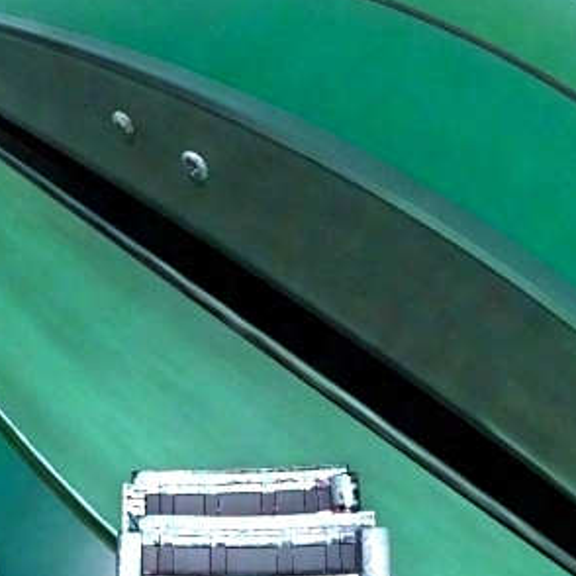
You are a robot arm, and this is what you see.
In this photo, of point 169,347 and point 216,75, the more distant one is point 169,347.
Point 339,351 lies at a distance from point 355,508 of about 0.064 metres.
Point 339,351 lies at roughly 0.176 metres from the camera.
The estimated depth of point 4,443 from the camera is 0.144 metres.
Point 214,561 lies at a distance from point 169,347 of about 0.084 metres.
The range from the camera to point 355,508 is 0.128 metres.
